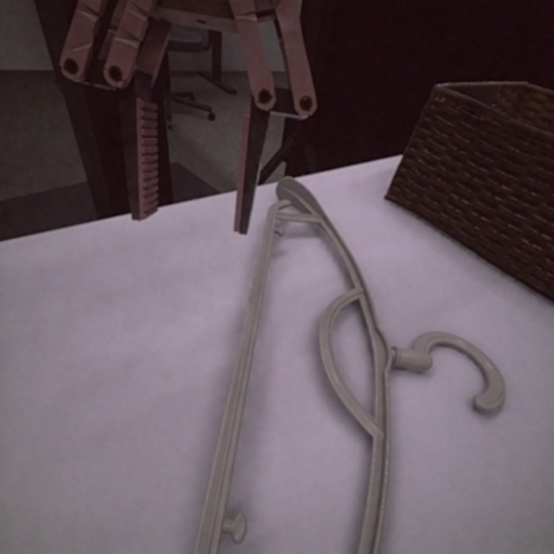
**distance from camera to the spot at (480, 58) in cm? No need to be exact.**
106 cm

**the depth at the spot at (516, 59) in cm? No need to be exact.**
100 cm

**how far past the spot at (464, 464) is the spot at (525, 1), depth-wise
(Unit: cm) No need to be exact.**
75 cm

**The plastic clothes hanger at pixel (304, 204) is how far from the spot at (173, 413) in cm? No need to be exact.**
24 cm

